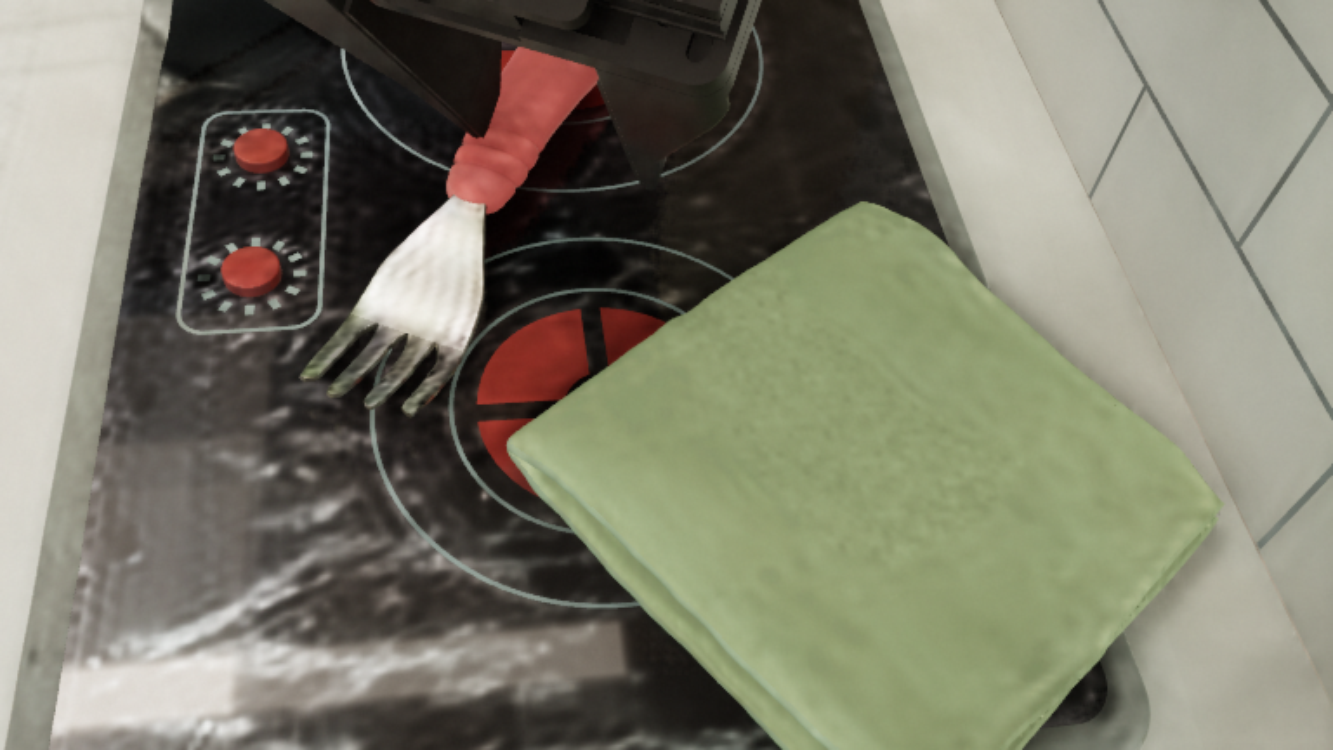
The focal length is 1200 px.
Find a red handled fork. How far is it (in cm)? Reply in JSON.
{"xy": [410, 306], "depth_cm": 25.1}
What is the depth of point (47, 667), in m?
0.201
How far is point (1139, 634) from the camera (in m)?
0.228
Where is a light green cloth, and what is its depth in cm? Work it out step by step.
Pixel: (917, 584)
Opposite edges: (691, 309), (1071, 689)
Apparent span = sqrt((1071 - 691)^2 + (689 - 309)^2) = 537 px
Real span ≈ 10.4 cm
Depth = focal length * real span / apparent span = 1200 * 10.4 / 537 = 23.2 cm
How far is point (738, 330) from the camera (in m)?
0.251
